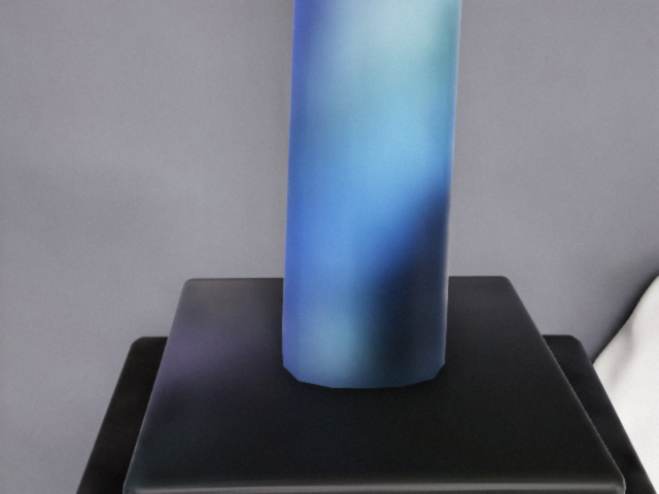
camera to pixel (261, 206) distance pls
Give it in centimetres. 15.7 cm
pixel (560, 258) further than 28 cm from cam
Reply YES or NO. NO
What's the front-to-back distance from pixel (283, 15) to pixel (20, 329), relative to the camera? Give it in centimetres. 3.1 cm
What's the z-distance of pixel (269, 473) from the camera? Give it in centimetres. 6.7 cm
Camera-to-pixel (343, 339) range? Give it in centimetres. 7.7 cm
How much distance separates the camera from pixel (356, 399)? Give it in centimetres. 7.8 cm
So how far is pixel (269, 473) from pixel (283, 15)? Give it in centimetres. 9.7 cm
